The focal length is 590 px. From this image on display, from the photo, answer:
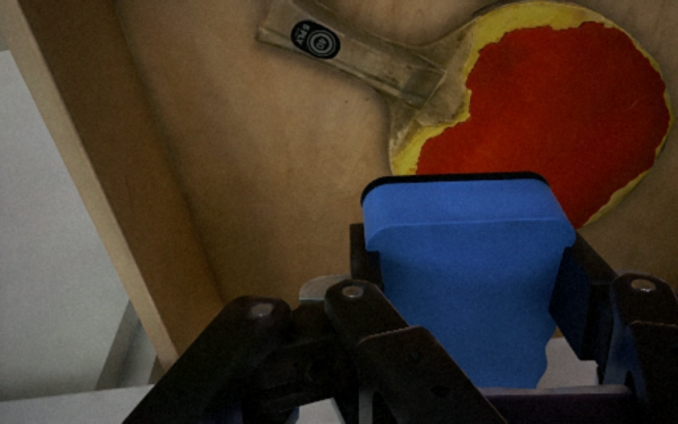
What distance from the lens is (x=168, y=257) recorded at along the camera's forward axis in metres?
0.344

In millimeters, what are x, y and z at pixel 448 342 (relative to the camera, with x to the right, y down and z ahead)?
(30, 36, 165)

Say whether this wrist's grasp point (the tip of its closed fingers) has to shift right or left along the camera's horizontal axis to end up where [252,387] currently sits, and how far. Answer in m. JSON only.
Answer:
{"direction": "left", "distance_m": 0.050}

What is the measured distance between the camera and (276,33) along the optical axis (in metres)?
0.299

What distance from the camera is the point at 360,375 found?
4.08 inches

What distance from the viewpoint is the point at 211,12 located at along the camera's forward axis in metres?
0.317

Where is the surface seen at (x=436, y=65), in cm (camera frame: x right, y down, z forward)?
(5.3, -7.9, 32.2)

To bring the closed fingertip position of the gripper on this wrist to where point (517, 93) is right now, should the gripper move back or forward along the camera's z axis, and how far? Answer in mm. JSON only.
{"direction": "forward", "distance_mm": 162}

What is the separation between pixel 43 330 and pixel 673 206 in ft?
1.385

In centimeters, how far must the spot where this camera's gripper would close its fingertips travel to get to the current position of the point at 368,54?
16.6

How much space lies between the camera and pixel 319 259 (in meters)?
0.417

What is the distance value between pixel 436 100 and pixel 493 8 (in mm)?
56

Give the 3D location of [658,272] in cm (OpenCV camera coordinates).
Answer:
(23.2, 4.4, 43.0)

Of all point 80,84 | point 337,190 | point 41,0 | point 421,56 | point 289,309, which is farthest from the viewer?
point 337,190

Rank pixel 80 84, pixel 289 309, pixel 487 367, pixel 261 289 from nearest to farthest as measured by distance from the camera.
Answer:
pixel 289 309 → pixel 487 367 → pixel 80 84 → pixel 261 289

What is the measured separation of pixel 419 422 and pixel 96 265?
398 millimetres

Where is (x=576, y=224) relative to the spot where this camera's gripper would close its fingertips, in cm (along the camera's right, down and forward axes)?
(12.4, -0.2, 22.1)

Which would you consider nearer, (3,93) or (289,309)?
(289,309)

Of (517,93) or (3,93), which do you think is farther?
(3,93)

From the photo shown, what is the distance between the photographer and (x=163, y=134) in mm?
358

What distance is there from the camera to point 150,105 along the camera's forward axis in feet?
1.138

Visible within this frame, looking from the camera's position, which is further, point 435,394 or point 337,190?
point 337,190

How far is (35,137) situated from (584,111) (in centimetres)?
55.6

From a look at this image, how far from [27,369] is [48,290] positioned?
7.3 centimetres

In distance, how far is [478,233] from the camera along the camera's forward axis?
0.144 metres

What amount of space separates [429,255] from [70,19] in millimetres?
207

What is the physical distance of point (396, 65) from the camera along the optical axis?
1.026 feet
